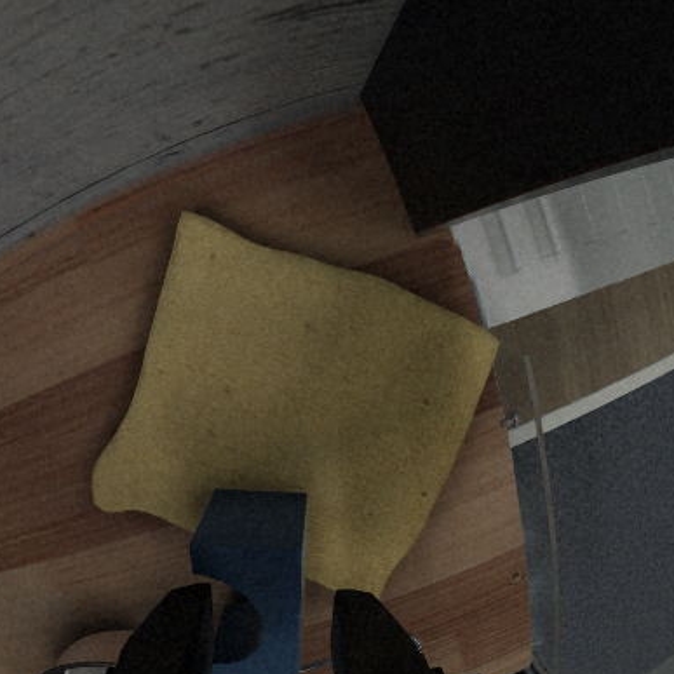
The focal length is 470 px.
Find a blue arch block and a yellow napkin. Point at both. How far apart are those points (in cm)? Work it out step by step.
Blue arch block: pixel (265, 554), depth ≈ 11.7 cm
Yellow napkin: pixel (328, 338), depth ≈ 13.7 cm
Gap in the image plane ≈ 6.1 cm
Depth gap = 13.7 - 11.7 = 2.0 cm
Distance = sqrt(gap in the image plane^2 + depth gap^2) = sqrt(6.1^2 + 2.0^2) = 6.4 cm
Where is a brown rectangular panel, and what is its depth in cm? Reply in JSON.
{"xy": [653, 373], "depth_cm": 26.6}
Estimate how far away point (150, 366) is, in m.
0.139
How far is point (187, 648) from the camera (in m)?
0.095
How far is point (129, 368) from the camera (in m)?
0.147
